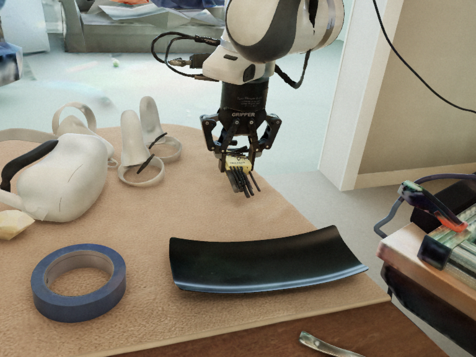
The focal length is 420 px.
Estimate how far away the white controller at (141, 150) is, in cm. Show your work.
Physical size ≈ 10.9 cm
Opposite edges: (141, 124), (141, 186)
Size in pixels = 186 - 124 = 62 px
Depth = focal length * physical size / size in pixels = 420 * 10.9 / 62 = 73.8 cm
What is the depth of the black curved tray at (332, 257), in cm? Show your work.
Physical size ≈ 26.1 cm
Opposite edges: (171, 268), (353, 254)
Size in pixels = sqrt((353 - 171)^2 + (268 - 254)^2) = 183 px
Depth = focal length * physical size / size in pixels = 420 * 26.1 / 183 = 59.9 cm
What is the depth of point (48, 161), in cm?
62.1
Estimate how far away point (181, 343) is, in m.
0.484
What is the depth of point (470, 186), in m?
0.751
